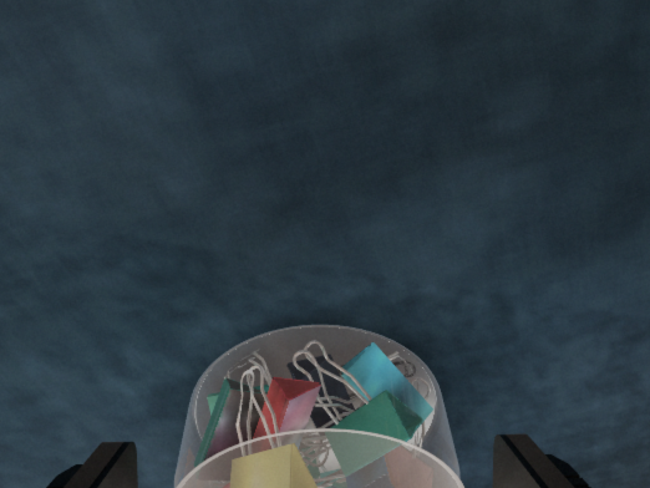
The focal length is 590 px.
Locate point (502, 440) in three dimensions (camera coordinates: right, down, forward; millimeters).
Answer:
(41, 46, 135)

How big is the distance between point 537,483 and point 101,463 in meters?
0.089

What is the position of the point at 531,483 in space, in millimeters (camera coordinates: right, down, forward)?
(42, 49, 117)

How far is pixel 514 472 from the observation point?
0.127 metres

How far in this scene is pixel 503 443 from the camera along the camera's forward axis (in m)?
0.134

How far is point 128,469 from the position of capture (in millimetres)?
134

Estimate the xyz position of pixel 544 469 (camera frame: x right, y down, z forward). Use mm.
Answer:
(45, 47, 119)

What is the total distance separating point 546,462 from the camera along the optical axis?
0.403 feet

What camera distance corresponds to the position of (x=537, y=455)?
0.126m

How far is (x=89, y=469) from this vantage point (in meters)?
0.122

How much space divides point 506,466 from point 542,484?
0.77 inches

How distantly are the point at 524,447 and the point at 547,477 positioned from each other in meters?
0.014

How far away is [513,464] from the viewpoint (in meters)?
0.127

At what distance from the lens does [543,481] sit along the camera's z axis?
0.377ft

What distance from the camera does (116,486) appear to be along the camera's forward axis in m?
0.126

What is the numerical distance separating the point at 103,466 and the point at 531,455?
9.1 cm
